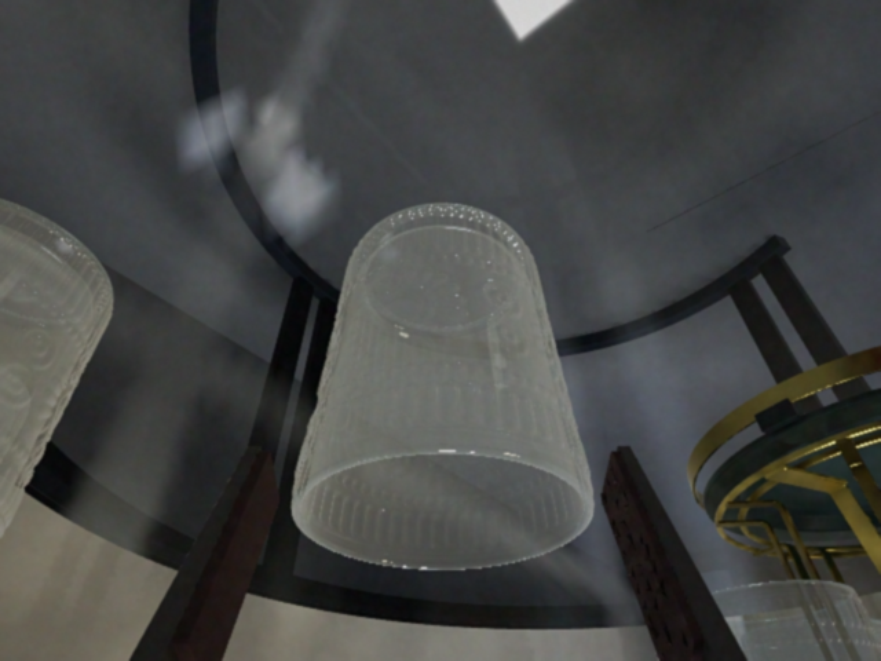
### Report fingertip-to-gold cup rack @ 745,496 range.
(A) 0.26 meters
(B) 0.12 meters
A

### Looking at the image, how far left or right of the fingertips is pixel 695,448?
(A) 0.15 meters to the right
(B) 0.15 meters to the left
A

### Compute the left/right, up/down and forward/back components of the move to pixel 828,532, in the hand frame.
(A) 0.25 meters to the right, 0.17 meters down and 0.13 meters forward
(B) 0.25 meters to the left, 0.17 meters up and 0.13 meters forward
(C) 0.25 meters to the right, 0.17 meters up and 0.13 meters forward
(D) 0.25 meters to the left, 0.17 meters down and 0.13 meters forward
A

